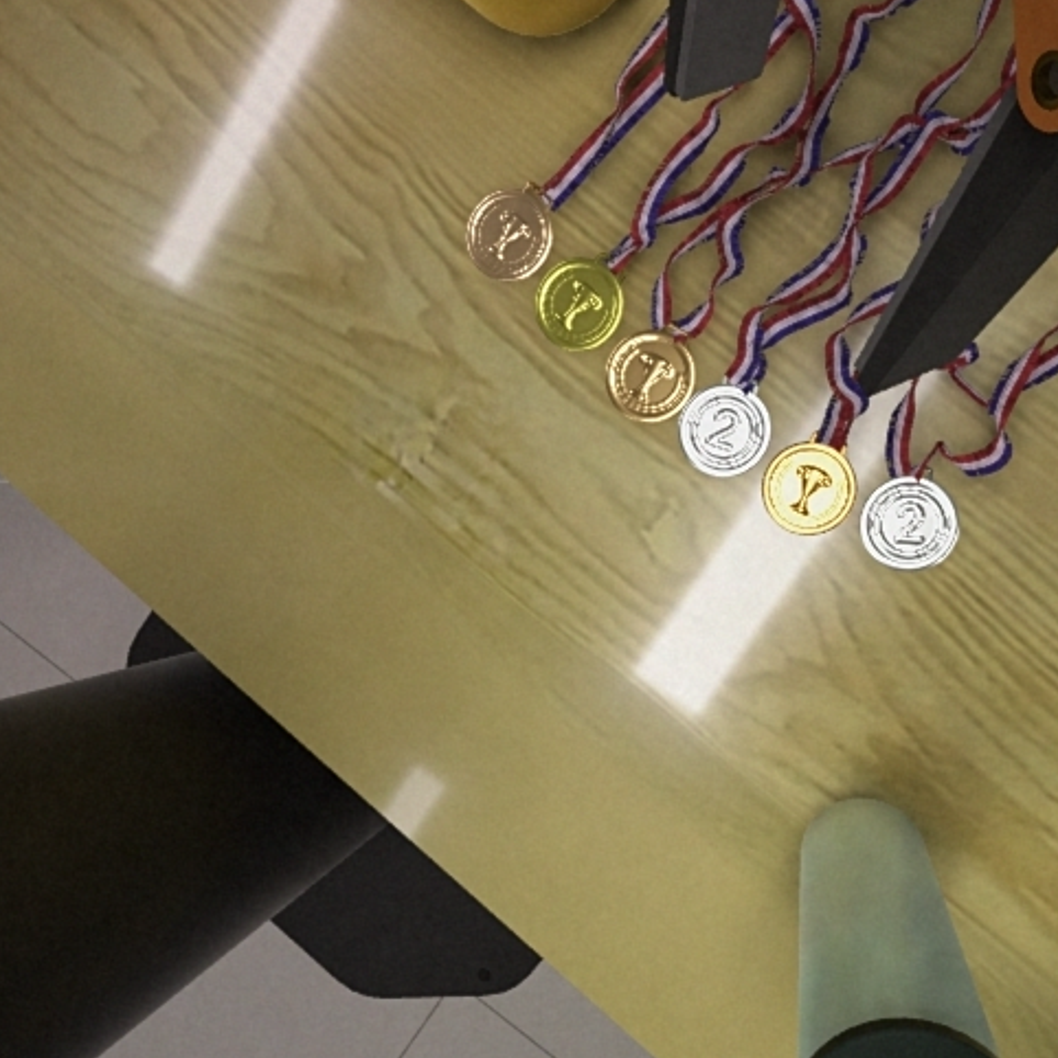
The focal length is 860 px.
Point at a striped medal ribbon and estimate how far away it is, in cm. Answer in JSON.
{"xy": [797, 284], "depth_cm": 33.9}
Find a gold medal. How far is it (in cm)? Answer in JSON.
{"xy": [806, 477], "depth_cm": 34.4}
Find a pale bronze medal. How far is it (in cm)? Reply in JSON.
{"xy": [521, 227], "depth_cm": 35.7}
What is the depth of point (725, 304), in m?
0.348
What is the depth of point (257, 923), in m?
0.429
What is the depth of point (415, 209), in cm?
36.8
